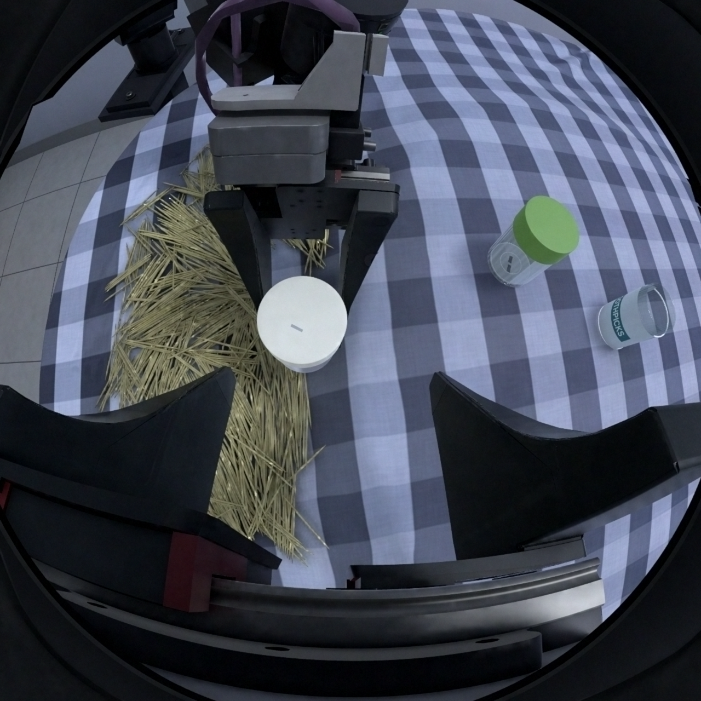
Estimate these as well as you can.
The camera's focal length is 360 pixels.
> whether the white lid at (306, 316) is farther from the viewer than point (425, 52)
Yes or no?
No.
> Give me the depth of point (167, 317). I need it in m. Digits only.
0.298
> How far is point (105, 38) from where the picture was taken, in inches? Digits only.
0.3
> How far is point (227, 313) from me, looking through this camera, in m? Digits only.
0.301
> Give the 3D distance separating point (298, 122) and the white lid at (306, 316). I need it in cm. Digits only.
11.0
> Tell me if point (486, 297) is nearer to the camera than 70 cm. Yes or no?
Yes.
